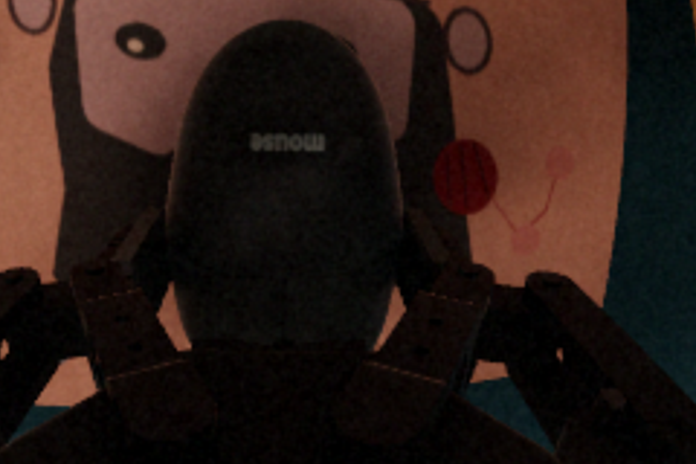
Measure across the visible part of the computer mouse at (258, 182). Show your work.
Actual size: about 5.9 cm
Endpoints: (168, 180), (400, 187)
Size in pixels = sqrt((400 - 168)^2 + (187 - 180)^2) = 232 px
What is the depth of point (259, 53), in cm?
12.9
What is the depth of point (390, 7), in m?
0.156
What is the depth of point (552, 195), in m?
0.175
